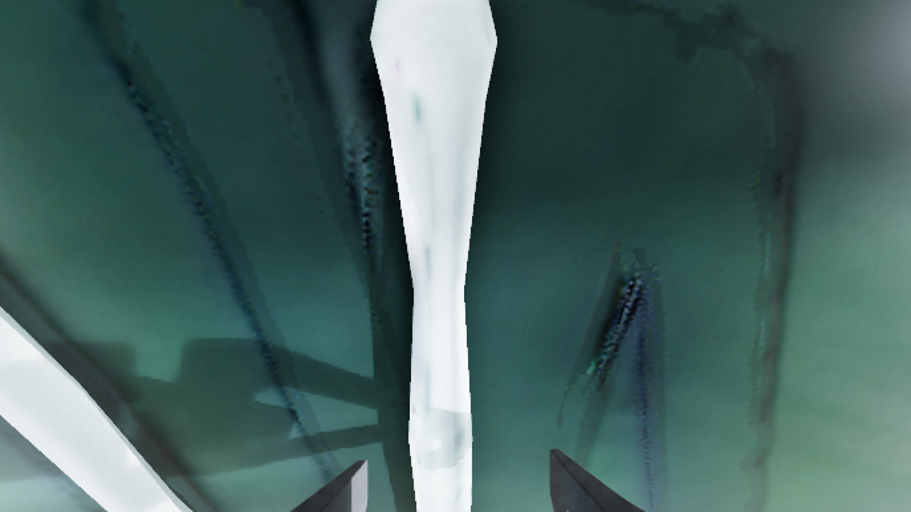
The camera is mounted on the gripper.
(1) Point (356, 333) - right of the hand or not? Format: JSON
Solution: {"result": false}
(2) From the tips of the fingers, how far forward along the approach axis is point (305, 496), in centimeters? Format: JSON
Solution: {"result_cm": 4.1}
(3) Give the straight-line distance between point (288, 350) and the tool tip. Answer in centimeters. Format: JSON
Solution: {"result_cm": 7.0}
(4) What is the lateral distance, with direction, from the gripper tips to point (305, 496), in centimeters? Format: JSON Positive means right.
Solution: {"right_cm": -7.0}
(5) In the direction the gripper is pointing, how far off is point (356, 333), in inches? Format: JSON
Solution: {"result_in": 0.4}
